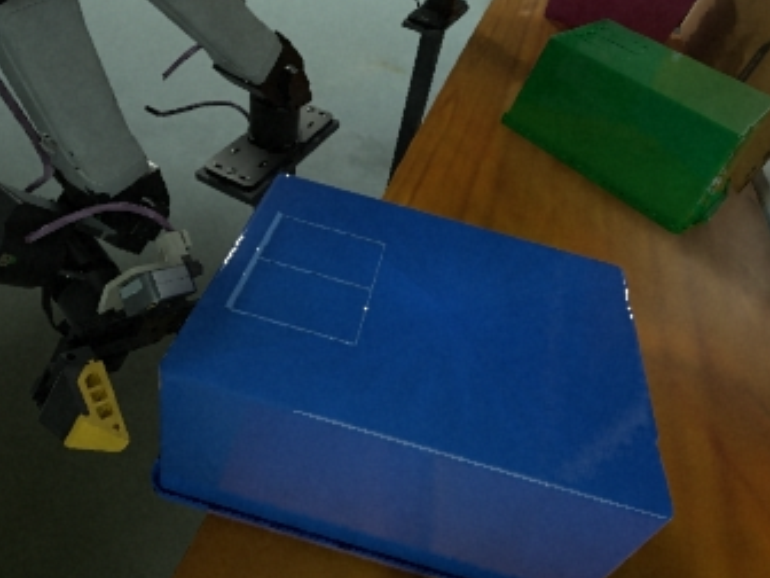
What does the green plastic bin seen at [594, 97] measure across (millimetres)? Leave out the unit. -> 301
Now find how far the green plastic bin seen at [594, 97] is from the blue plastic bin seen at [429, 423]. In millimetres, please. Leave out the unit. -> 577
width of the blue plastic bin seen at [429, 423] (millimetres)? Leave out the unit. -> 275
